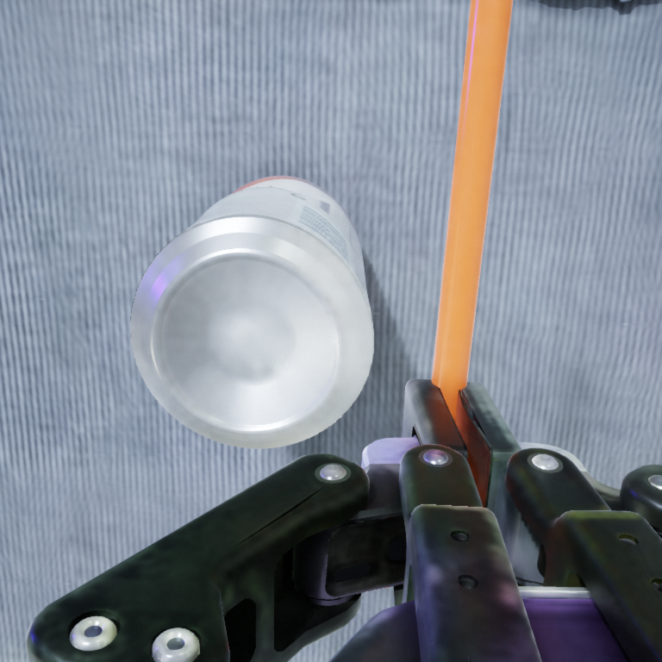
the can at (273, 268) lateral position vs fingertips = Left by 40mm
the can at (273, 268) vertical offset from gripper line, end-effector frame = Up by 31mm
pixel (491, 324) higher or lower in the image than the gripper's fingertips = Higher
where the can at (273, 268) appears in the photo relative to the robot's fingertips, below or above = Above
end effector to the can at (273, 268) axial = 25mm
